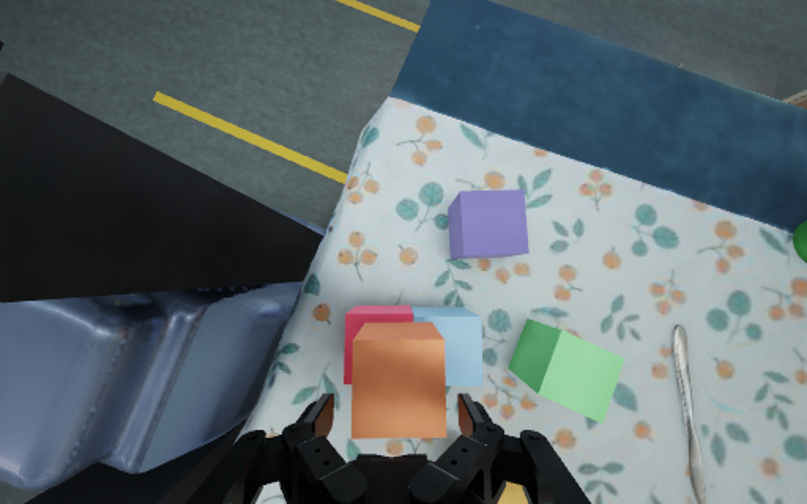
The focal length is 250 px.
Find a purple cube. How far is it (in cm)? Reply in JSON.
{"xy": [503, 232], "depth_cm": 26.6}
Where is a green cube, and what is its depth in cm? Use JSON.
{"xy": [585, 364], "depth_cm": 25.3}
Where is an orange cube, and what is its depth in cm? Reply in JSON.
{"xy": [405, 369], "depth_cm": 18.4}
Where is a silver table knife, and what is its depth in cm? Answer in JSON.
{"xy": [699, 485], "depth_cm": 30.9}
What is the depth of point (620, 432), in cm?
31.5
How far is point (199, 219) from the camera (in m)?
0.292
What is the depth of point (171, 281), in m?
0.282
